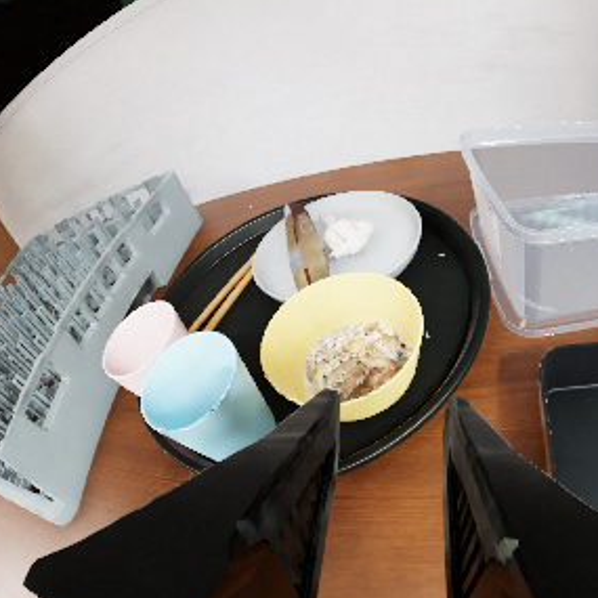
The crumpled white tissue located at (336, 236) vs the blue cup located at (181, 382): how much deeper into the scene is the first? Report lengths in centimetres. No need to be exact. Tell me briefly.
Roughly 12 cm farther from the camera.

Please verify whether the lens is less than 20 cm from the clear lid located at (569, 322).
no

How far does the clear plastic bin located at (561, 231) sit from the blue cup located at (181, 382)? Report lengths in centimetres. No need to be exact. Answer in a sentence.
That's roughly 28 cm.

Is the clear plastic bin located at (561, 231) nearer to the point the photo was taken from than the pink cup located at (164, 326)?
yes

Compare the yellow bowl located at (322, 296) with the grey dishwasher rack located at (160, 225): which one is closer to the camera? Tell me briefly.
The yellow bowl, I think.

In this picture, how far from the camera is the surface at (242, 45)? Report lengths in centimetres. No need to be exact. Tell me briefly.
46 cm or so.

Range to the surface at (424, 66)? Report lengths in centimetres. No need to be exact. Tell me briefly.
43 cm from the camera.

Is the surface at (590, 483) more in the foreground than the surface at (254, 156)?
yes

